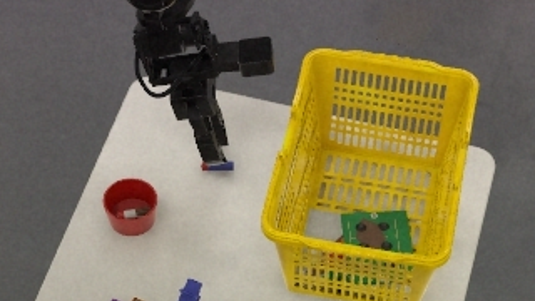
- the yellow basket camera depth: 6.9 feet
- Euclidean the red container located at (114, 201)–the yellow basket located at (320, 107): 1.1 feet
